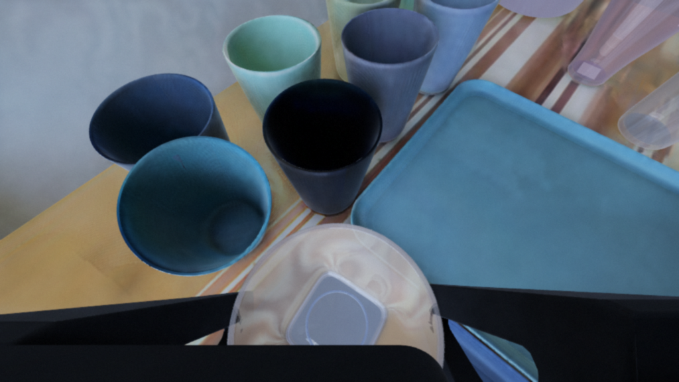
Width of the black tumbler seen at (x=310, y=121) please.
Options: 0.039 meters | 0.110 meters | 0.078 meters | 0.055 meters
0.078 meters
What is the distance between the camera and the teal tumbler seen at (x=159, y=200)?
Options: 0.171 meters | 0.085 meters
0.171 meters
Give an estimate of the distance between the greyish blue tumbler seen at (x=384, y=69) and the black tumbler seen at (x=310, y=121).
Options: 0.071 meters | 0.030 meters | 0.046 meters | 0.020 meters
0.071 meters
